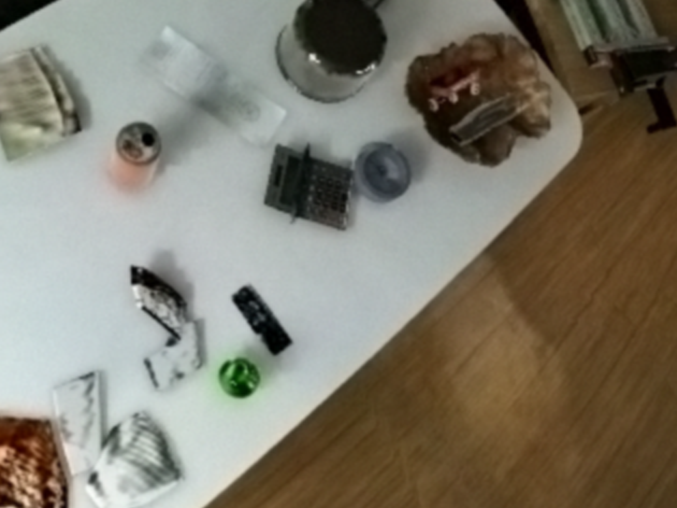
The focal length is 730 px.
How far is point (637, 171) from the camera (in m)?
2.46
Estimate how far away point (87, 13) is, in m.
1.12
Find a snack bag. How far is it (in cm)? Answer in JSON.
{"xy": [3, 466], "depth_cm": 83.9}
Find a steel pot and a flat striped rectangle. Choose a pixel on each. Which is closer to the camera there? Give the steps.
Steel pot: at (329, 72), depth ~ 113.6 cm
Flat striped rectangle: at (22, 85), depth ~ 102.5 cm
Comparison: 102.5 < 113.6
Closer to the camera: flat striped rectangle
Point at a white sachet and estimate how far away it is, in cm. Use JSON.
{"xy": [87, 412], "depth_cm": 91.5}
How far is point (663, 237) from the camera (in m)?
2.41
